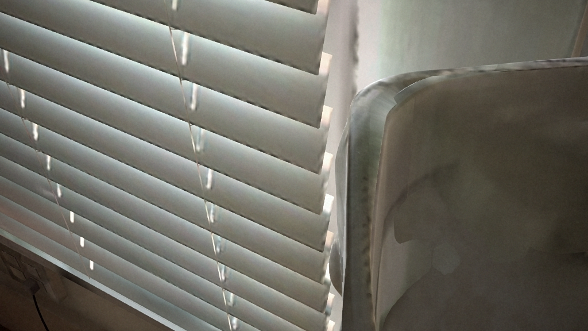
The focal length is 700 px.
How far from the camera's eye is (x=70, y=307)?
4.042 feet

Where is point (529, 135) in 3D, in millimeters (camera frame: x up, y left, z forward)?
(11, -87, 259)

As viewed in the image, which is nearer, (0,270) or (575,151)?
(575,151)

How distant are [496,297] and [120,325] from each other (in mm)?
946

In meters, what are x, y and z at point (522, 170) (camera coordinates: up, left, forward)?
(-0.002, -0.088, 0.270)

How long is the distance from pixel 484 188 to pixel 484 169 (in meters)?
0.010

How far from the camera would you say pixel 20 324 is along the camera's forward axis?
4.573 feet

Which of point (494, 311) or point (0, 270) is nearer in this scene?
point (494, 311)

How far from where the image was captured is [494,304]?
0.320 m

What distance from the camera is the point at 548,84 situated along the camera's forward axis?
9.65 inches

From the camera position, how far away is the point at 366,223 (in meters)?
0.190

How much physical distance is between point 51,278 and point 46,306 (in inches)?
5.31

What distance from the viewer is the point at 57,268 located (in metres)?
1.032

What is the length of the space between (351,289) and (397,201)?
0.087m

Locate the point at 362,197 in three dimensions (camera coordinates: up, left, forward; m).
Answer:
(-0.009, -0.019, 0.195)

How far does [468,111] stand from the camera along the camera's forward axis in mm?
248

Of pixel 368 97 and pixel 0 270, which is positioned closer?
pixel 368 97

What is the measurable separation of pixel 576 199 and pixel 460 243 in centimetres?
4.9

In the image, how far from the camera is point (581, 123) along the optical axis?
25.7cm

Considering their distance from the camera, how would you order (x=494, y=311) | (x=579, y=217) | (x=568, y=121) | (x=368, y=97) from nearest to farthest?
(x=368, y=97), (x=568, y=121), (x=579, y=217), (x=494, y=311)

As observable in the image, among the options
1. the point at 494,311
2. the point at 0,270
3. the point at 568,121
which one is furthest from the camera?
the point at 0,270

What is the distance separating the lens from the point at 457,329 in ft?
1.083

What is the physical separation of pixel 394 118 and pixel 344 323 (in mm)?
82
